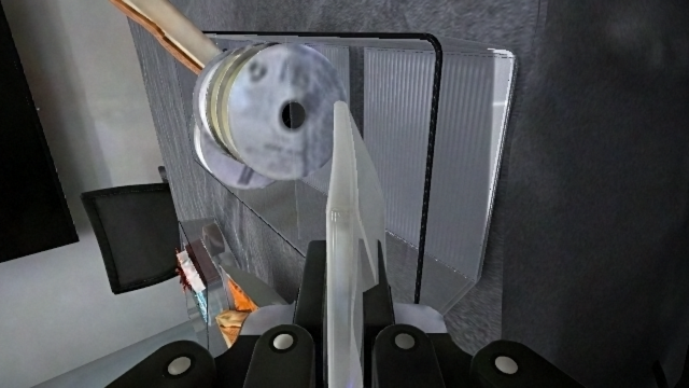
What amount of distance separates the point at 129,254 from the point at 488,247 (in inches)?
67.32

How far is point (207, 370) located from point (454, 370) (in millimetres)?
48

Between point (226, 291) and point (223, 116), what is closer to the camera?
point (223, 116)

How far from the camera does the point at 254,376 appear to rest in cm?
6.6

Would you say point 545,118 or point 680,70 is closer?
point 545,118

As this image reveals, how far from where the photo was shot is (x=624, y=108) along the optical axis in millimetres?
190

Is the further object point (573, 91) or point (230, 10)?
point (230, 10)

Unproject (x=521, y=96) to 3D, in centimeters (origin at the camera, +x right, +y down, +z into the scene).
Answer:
(7.4, -4.1, 15.4)

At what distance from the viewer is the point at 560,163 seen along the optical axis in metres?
0.184

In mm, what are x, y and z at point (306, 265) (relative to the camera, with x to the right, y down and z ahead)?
(-11, 20, 102)

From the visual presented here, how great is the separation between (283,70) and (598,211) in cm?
19.6

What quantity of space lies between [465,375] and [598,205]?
0.181m

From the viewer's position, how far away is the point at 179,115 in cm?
65.9

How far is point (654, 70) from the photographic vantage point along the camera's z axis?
19.1 centimetres

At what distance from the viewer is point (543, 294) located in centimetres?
20.3

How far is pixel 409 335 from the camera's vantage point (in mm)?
75

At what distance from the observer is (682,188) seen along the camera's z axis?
0.790 ft
